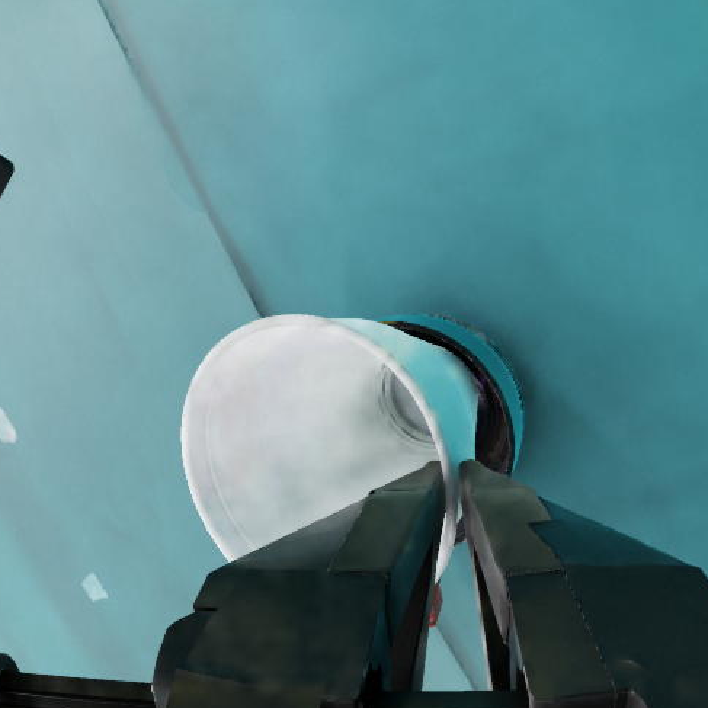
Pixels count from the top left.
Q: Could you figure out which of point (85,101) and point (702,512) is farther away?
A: Point (85,101).
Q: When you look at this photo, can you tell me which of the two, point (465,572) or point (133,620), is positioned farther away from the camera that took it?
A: Point (133,620).
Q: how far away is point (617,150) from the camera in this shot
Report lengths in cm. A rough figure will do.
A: About 25 centimeters.
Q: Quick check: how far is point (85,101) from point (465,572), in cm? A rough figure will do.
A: About 27 centimeters.
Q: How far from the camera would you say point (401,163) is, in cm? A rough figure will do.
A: About 27 centimeters.
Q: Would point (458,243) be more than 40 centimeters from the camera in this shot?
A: No.
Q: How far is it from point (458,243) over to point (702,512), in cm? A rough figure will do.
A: About 14 centimeters.
